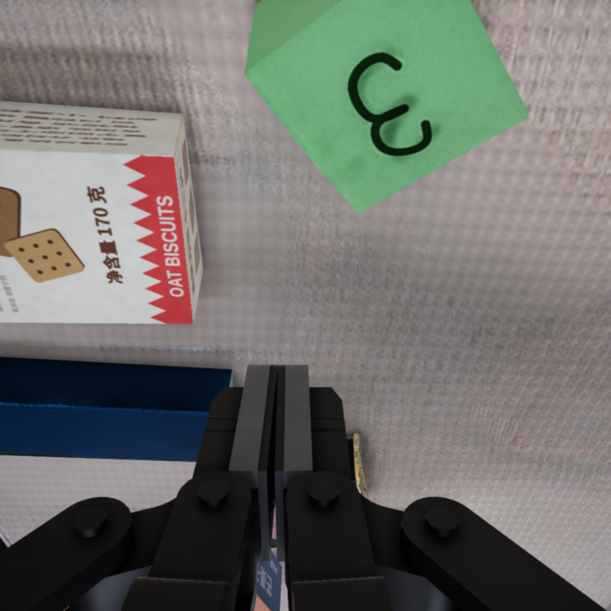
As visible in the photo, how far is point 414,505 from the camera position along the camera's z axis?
3.92 inches

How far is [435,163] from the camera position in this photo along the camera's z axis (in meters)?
0.224

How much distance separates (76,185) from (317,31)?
120mm

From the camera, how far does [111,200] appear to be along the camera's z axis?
25.9 cm

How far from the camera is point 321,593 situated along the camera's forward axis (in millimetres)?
79

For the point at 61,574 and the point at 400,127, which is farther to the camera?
the point at 400,127

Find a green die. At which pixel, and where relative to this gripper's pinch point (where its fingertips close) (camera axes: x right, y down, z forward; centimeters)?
(431, 91), offset (4.7, -9.4, 6.5)

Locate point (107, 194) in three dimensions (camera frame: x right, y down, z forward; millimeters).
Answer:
(-81, -46, 257)

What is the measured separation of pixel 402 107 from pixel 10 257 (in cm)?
18.4

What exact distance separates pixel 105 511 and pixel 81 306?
0.220 meters

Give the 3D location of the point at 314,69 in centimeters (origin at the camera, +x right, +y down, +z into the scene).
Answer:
(0.3, -7.6, 20.2)

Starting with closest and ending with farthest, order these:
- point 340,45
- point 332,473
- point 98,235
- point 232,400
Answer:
1. point 332,473
2. point 232,400
3. point 340,45
4. point 98,235

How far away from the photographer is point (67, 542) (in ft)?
0.305

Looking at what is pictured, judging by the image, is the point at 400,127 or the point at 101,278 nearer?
the point at 400,127

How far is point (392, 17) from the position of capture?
19.0 cm

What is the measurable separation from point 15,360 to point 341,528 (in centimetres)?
35.1

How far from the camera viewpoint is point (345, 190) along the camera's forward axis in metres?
0.232

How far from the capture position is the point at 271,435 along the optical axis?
4.74 inches
